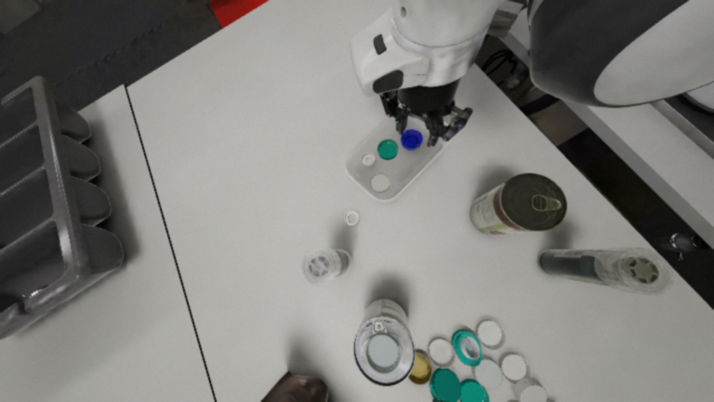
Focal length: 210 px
1. Looking at this photo, would you say the spot at (42, 190) is nearer to the camera than the tin can at (535, 200)?
no
2. How much farther from the camera is the spot at (653, 115) than the spot at (564, 252) (mm)? Spell it out.
fifty-four millimetres
3. What's the distance between the spot at (653, 115) and the tin can at (535, 200) (mm)? Spell it out.
three hundred thirteen millimetres
4. I want to know how far the spot at (38, 253) is from the camera. (Unit: mm) Spell it out.
four hundred twenty-five millimetres
